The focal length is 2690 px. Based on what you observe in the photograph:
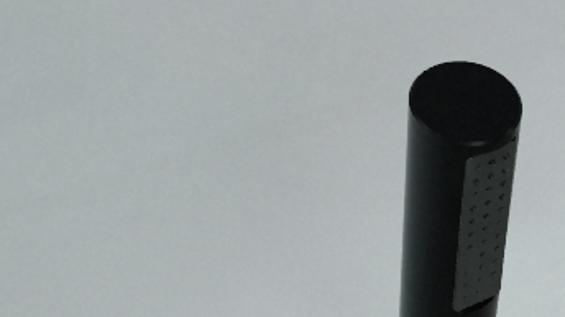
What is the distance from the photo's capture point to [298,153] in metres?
1.582

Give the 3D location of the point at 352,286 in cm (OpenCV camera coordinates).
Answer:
(3.9, 7.2, 152.2)

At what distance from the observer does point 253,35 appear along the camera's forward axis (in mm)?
1567

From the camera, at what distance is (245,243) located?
153.9cm

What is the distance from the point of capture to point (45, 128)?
1537 millimetres

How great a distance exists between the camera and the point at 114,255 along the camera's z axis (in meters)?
1.530

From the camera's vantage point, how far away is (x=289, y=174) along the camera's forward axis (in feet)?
5.158

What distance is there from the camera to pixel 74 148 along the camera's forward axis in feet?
5.081

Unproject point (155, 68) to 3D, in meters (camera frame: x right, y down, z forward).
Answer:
(-0.073, -0.052, 1.550)

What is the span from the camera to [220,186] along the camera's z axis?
1.565m

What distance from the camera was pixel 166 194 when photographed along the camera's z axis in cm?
155.9

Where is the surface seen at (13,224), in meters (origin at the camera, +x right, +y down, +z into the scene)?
(-0.153, 0.037, 1.539)
